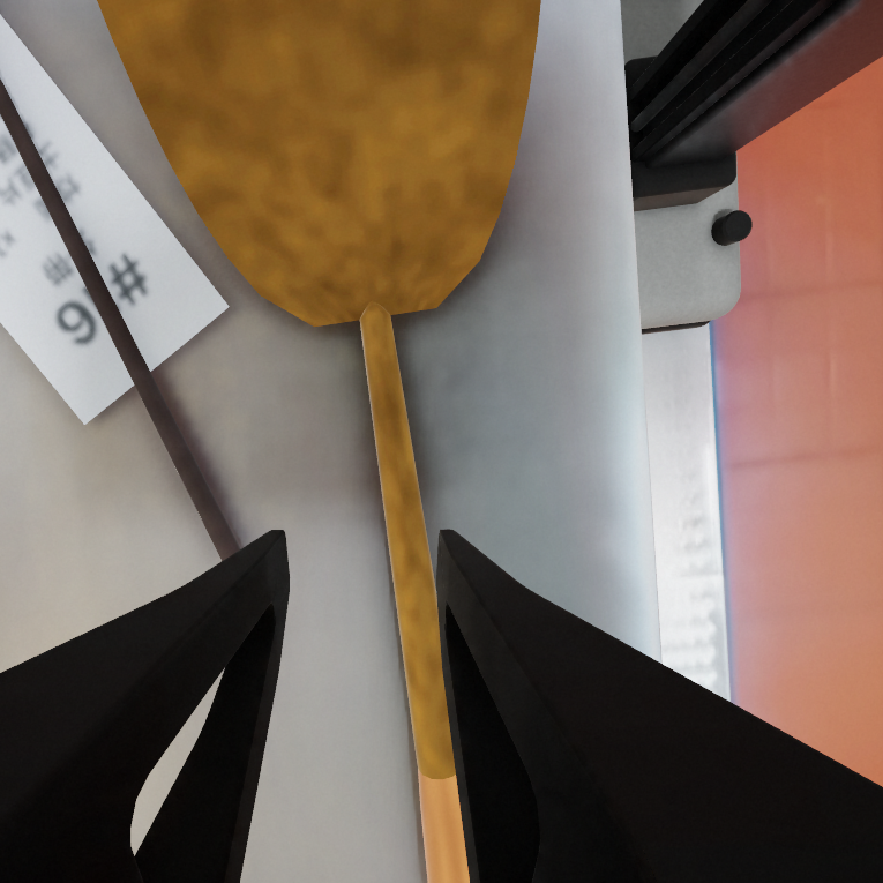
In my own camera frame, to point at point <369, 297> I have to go up.
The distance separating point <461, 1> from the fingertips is 11.3 cm.
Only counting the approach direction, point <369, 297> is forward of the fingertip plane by 6.5 cm.
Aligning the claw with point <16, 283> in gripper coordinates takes 10.3 cm to the left and 4.2 cm up.
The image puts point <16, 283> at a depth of 15.4 cm.
